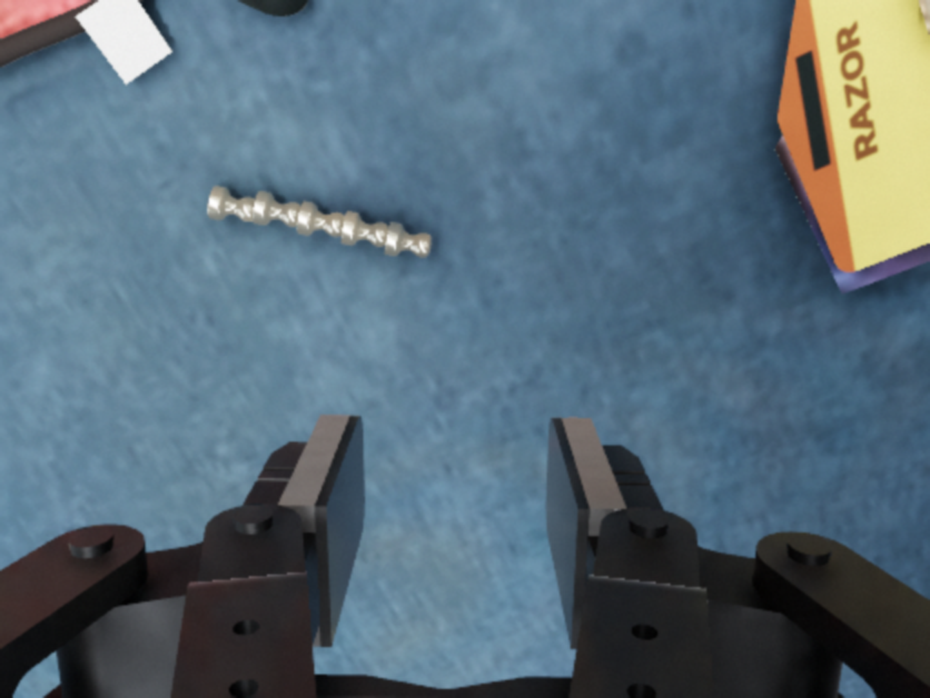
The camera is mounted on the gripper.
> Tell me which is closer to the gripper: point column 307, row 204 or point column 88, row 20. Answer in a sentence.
Closer one's point column 307, row 204.
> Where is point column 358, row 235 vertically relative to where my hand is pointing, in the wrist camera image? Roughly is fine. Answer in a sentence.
Shift 1 centimeter up to line up.
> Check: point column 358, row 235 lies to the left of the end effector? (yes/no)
yes
